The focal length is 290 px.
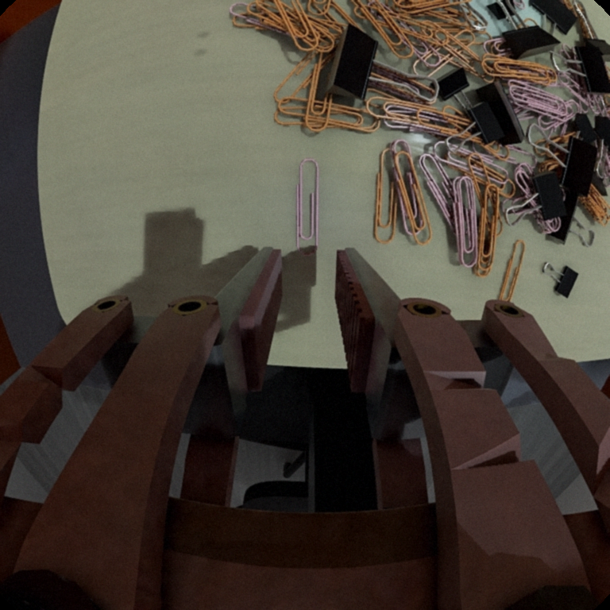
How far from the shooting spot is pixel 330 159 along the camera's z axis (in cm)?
12.2

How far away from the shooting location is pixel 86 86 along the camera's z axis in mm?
98

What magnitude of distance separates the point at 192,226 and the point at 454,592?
0.154 m

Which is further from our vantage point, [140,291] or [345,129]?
[140,291]

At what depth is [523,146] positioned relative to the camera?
11.2cm

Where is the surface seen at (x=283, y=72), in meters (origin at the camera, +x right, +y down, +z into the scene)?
(-0.010, -0.108, 0.104)

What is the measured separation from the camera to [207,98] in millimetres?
109

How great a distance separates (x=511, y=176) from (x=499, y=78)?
5.7 cm

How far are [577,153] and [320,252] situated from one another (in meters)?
0.161

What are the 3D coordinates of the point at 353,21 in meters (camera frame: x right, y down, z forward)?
(0.024, -0.137, 0.091)

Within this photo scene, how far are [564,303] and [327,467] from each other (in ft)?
1.100

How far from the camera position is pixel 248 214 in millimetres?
134

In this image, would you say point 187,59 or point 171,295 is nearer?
point 187,59

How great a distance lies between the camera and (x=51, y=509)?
0.039ft

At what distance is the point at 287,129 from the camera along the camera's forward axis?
0.117m

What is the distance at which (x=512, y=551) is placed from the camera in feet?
0.035

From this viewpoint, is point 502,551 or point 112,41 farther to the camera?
point 112,41
